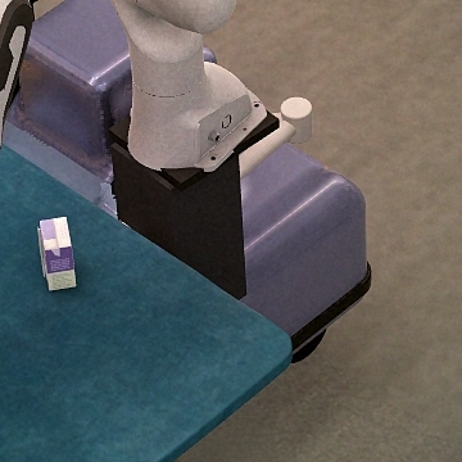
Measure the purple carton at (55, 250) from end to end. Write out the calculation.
Real size ≈ 10.4 cm
Edges: (51, 219), (61, 288)
Size in pixels = √((61 − 51)² + (288 − 219)²) = 70 px
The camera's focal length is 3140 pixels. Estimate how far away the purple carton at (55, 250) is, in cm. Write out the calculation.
Distance = focal length × real size ÷ size in pixels = 3140 × 10.4 ÷ 70 = 466.5 cm
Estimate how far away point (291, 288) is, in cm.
522.2
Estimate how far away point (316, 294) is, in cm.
529.0
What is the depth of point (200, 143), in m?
4.77
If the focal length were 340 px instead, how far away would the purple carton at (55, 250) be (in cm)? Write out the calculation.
Distance = focal length × real size ÷ size in pixels = 340 × 10.4 ÷ 70 = 50.5 cm
